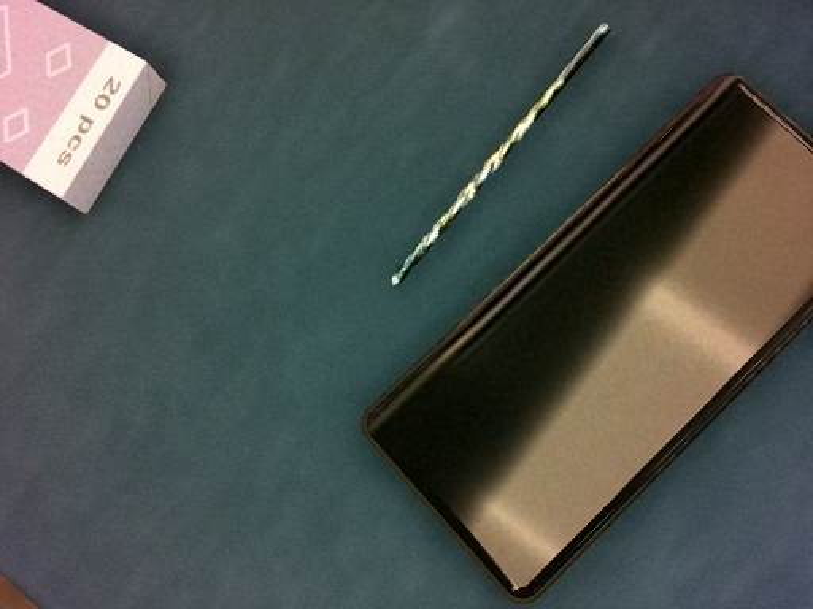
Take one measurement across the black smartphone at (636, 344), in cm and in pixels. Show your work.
Actual span ~ 7.6 cm
Opposite edges: (539, 243), (711, 422)
Apparent span = sqrt((711 - 539)**2 + (422 - 243)**2) = 248 px
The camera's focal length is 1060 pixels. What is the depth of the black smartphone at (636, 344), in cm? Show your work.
Depth = focal length * actual span / apparent span = 1060 * 7.6 / 248 = 32.5 cm
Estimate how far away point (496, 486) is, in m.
0.324
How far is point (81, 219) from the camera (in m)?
0.362
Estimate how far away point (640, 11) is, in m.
0.354
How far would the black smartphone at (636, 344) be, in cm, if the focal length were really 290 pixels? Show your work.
Depth = focal length * actual span / apparent span = 290 * 7.6 / 248 = 8.9 cm
